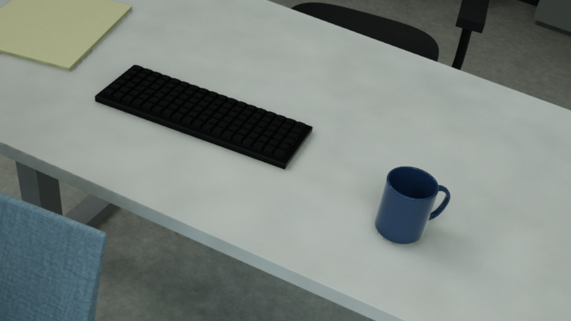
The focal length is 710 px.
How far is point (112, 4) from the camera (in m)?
1.489
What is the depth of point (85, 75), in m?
1.295
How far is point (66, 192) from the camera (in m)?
2.118
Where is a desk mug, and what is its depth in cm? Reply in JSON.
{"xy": [413, 213], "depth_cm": 105.7}
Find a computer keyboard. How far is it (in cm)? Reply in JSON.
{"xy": [188, 116], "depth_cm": 122.8}
